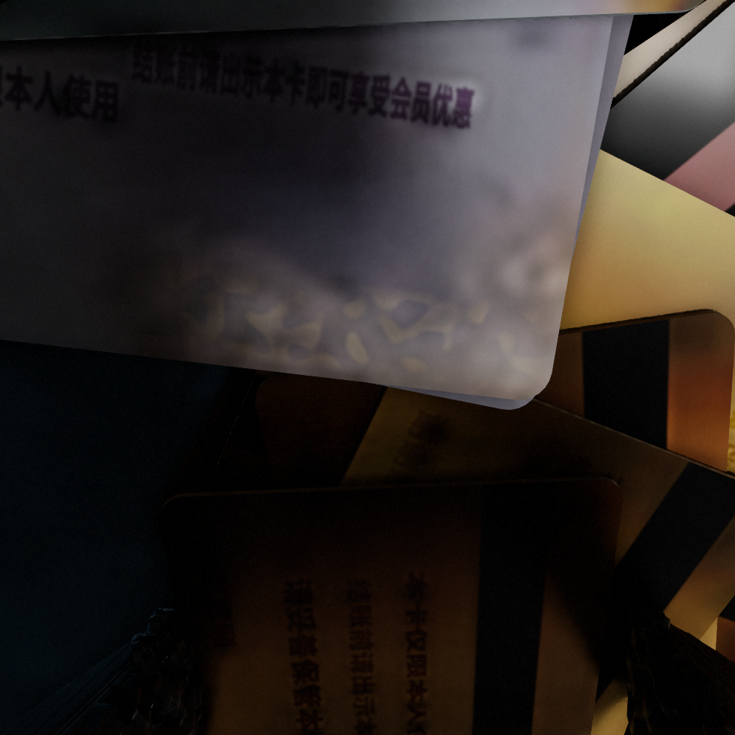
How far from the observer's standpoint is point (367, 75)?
0.073 metres

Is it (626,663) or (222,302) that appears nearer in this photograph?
(222,302)

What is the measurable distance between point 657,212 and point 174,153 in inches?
1.92

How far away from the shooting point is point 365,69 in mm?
73

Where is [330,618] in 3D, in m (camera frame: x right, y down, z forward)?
(-0.005, 0.031, 0.098)

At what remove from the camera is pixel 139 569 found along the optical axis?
10.5 centimetres

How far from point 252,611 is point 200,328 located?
0.039 metres

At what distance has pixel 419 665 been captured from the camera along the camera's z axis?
10.2 centimetres

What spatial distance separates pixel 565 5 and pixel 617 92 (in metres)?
0.013

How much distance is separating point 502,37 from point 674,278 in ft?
0.104

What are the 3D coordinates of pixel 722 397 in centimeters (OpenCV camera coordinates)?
(4.1, 0.3, 8.9)

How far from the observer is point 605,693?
0.107 m

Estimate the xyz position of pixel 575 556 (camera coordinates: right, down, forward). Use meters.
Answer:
(0.025, 0.023, 0.095)

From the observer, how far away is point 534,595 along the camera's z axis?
0.319 feet

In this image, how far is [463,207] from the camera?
0.075 metres

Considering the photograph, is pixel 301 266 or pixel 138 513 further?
pixel 138 513

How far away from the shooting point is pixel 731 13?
2.97 inches

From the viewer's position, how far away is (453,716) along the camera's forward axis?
106mm

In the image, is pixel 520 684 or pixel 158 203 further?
pixel 520 684

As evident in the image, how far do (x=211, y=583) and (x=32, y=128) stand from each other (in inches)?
2.11

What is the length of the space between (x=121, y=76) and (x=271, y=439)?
0.131ft
